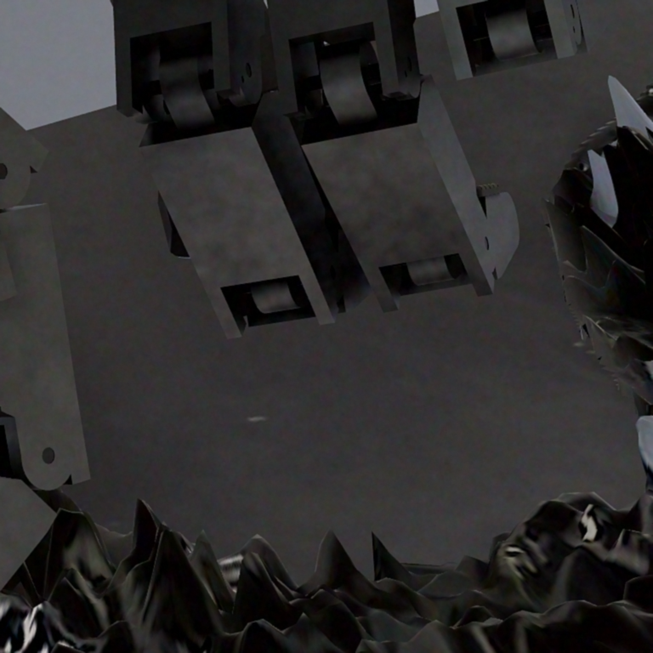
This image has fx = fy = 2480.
3D dist point x=396, y=44 to point x=161, y=647 = 0.128 m
point x=116, y=533 z distance from camera = 0.559 m
estimated depth of point x=652, y=457 = 0.595 m
point x=275, y=270 z distance from camera = 0.511 m
